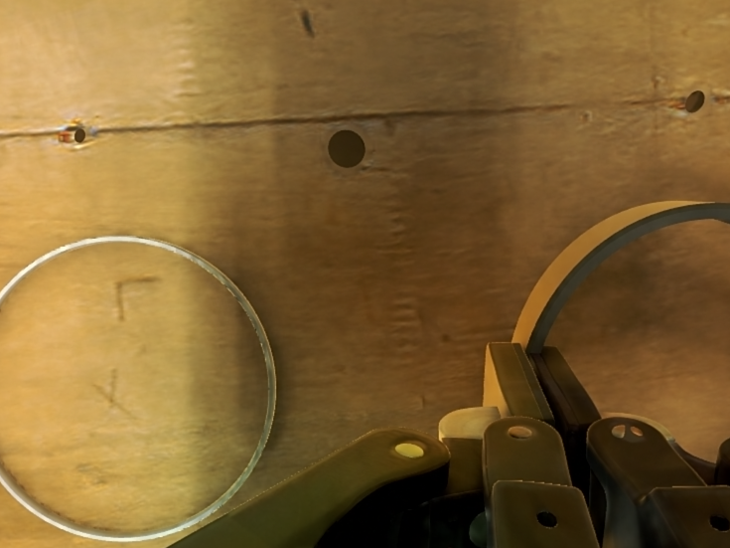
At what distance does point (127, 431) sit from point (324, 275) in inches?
2.60

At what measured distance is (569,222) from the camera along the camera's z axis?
206 millimetres

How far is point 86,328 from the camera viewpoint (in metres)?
0.209

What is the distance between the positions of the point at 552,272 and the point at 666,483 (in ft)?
0.235

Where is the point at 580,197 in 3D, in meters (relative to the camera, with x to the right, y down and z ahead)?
(0.056, -0.020, 0.206)

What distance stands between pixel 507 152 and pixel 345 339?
0.064 m

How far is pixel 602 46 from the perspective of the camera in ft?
0.668

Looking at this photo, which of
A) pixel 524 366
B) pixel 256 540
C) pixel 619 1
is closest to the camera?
pixel 256 540

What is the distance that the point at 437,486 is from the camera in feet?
0.383

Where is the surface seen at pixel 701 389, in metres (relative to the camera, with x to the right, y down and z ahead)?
(0.088, 0.030, 0.208)

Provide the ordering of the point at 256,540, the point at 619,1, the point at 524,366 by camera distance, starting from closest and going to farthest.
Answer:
the point at 256,540
the point at 524,366
the point at 619,1

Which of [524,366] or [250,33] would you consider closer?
[524,366]

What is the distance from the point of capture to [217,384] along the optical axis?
209 millimetres

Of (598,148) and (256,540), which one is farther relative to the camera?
(598,148)

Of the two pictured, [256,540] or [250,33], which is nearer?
[256,540]

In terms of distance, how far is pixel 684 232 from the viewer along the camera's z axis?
8.10 inches

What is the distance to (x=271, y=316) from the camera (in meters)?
0.208

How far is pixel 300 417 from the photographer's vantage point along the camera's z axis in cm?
20.9

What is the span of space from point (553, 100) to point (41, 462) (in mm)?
164

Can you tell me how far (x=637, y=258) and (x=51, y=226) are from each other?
0.153 metres

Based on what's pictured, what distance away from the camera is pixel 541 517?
97 mm

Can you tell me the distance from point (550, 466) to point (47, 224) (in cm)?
14.9

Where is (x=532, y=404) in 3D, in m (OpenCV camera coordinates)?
(0.029, 0.023, 0.138)
